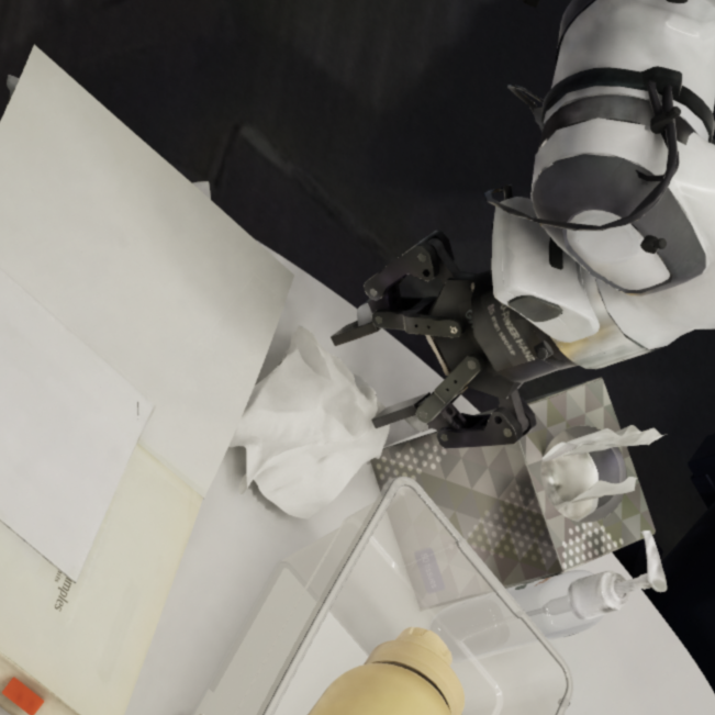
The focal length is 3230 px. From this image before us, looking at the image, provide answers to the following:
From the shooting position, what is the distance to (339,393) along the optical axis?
2.09 m

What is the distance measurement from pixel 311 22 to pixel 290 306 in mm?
1285

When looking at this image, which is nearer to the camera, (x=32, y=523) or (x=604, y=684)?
(x=32, y=523)

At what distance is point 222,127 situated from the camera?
3282 mm

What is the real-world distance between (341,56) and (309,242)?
0.24m

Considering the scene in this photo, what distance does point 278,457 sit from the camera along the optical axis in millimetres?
2092

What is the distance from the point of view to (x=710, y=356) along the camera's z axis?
149.57 inches

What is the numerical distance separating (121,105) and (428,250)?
122.6 centimetres

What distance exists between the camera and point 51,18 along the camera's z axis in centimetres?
314.3

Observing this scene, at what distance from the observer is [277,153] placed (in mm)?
3333

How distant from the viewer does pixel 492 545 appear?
2.15 m

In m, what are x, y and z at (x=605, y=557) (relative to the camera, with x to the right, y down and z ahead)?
(0.181, 0.146, 2.364)

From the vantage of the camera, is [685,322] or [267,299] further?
[267,299]

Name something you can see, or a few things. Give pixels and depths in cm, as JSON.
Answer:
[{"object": "white crumpled sheet", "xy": [283, 437], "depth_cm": 209.9}]

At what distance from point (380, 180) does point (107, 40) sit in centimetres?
39.0

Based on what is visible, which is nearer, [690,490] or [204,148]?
[204,148]

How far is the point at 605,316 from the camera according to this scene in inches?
75.34

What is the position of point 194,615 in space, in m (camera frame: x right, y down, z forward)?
(-0.103, 0.163, 2.042)
